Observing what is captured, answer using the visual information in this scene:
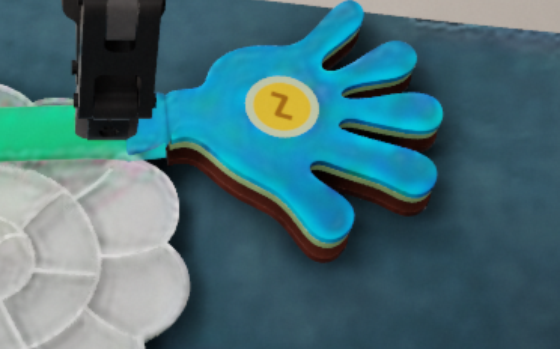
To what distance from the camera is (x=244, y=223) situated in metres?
0.89

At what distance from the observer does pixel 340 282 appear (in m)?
0.88

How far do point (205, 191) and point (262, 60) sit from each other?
0.07 m

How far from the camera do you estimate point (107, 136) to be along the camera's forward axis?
0.69 m

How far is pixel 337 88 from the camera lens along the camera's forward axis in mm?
917

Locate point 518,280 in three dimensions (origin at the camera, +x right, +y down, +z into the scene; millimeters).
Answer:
(108, 48, 896)

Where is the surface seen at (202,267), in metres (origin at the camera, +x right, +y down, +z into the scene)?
(-0.035, 0.041, 0.879)

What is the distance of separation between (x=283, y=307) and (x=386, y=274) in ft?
0.17

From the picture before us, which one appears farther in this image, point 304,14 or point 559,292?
point 304,14

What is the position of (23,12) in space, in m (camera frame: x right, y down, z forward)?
(-0.122, -0.077, 0.940)

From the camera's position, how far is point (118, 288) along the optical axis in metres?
0.86

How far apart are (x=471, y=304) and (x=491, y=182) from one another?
6.6 cm

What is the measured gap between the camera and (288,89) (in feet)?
2.99

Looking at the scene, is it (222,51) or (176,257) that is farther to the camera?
(222,51)

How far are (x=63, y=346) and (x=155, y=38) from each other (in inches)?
10.26

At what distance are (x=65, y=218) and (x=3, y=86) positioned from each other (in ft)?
0.23

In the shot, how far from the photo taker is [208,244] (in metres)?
0.89

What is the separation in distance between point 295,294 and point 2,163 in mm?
143

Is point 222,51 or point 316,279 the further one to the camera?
point 222,51

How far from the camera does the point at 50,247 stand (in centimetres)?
87.2

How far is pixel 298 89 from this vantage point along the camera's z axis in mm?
912
